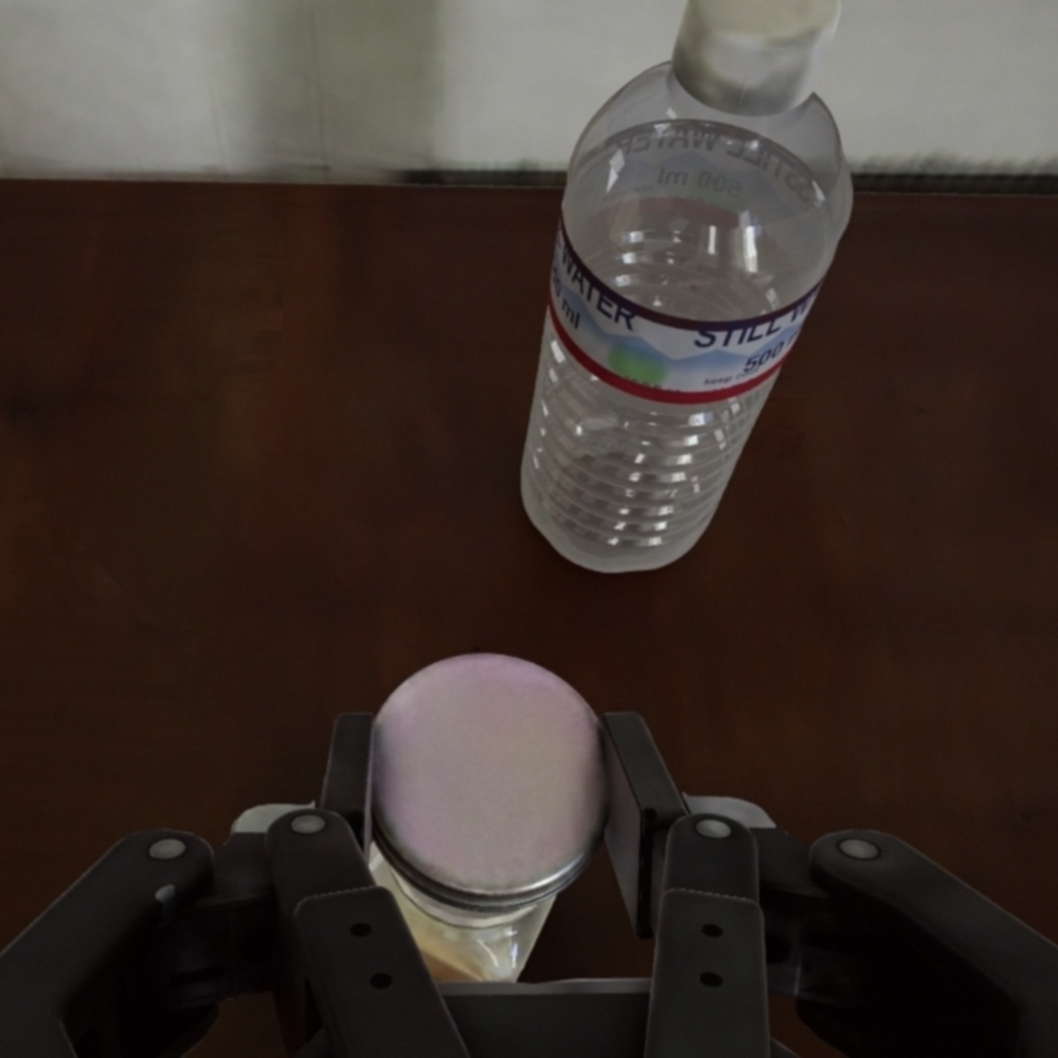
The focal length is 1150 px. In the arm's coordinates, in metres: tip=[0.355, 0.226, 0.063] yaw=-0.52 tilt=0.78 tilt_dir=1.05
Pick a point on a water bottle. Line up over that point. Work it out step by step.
Water bottle: pixel (676, 224)
Spot straight below the gripper: (475, 816)
Gap right in the image ≈ 0.044 m
Gap up in the image ≈ 0.112 m
Image right, in the arm's axes = (cos(yaw), sin(yaw)) = (cos(-0.52), sin(-0.52)) = (0.868, -0.497)
Image up, in the arm's axes = (-sin(yaw), cos(yaw)) = (0.497, 0.868)
Move = gap right · image right + gap up · image up = 0.044 · (0.868, -0.497) + 0.112 · (0.497, 0.868) = (0.094, 0.075) m
New position = tip + move = (0.355, 0.226) + (0.094, 0.075) = (0.449, 0.301) m
Distance to move = √(0.094² + 0.075²) = 0.120 m
Lined up before the move (within 0.02 m)? 0.120 ≥ 0.02, so no
